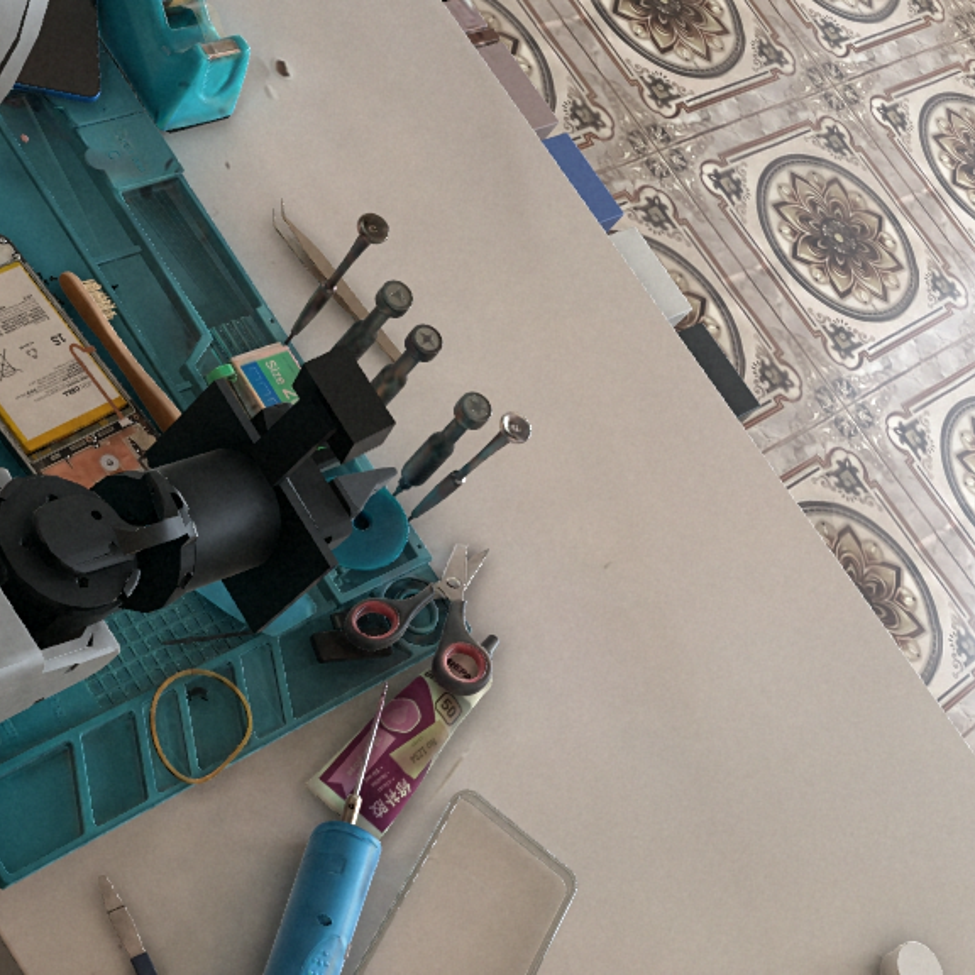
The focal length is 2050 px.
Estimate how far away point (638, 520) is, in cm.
121.4
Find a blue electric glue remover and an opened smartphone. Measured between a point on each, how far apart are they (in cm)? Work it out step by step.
Blue electric glue remover: at (329, 894), depth: about 93.9 cm
Opened smartphone: at (119, 437), depth: about 103.1 cm
Offset in the image plane: about 24.2 cm
Depth offset = 103.1 - 93.9 = 9.2 cm
Total distance = sqrt(offset in the image plane^2 + depth offset^2) = sqrt(24.2^2 + 9.2^2) = 25.9 cm
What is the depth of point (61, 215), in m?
1.087
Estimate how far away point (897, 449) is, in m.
2.591
